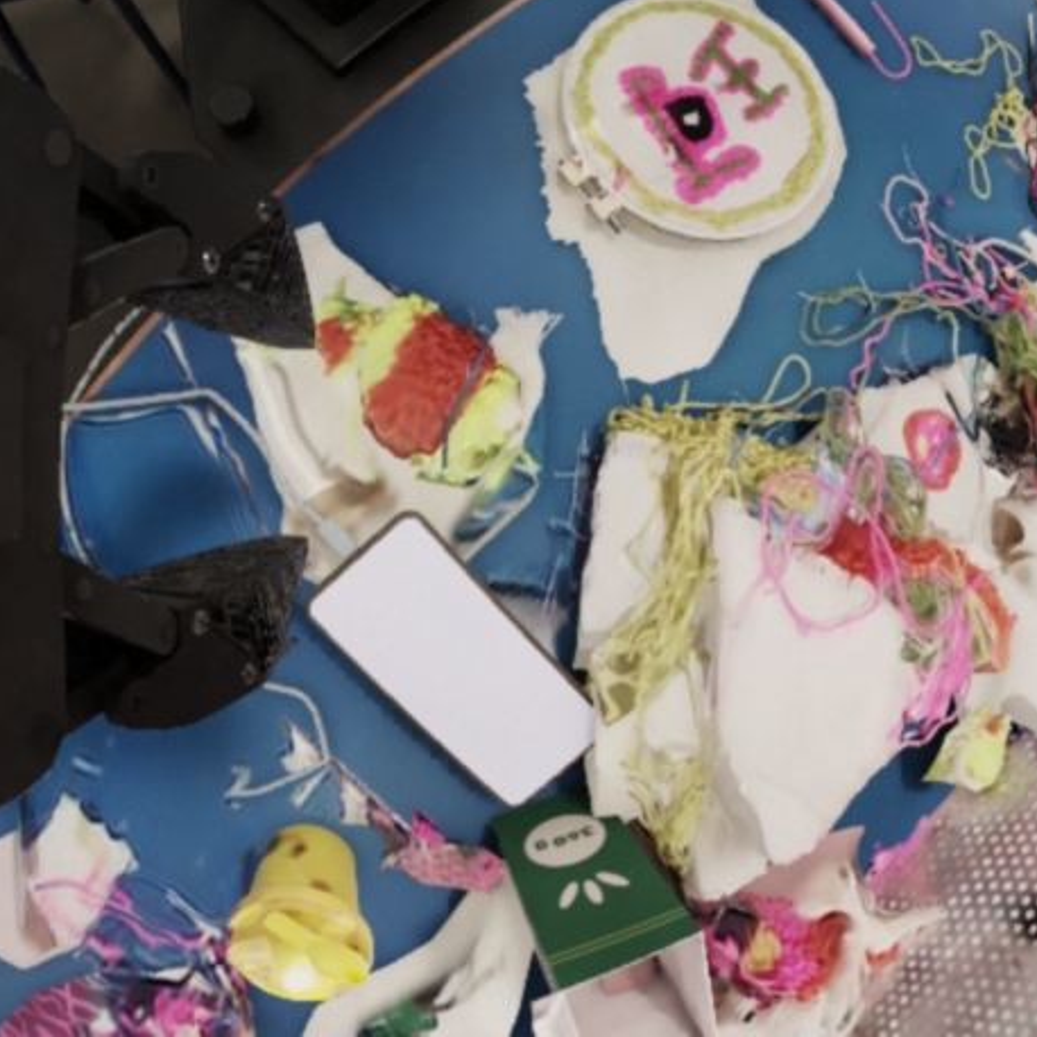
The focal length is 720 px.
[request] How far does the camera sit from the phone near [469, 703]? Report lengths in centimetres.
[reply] That's 34.0 cm.
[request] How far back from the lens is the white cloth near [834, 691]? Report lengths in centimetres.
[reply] Around 32.5 cm.
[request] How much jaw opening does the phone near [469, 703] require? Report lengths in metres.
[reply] It's about 0.073 m across.
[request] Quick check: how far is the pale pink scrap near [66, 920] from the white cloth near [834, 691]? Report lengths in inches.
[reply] Roughly 19.3 in.
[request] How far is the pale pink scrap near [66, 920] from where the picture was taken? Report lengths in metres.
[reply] It's roughly 0.329 m from the lens.
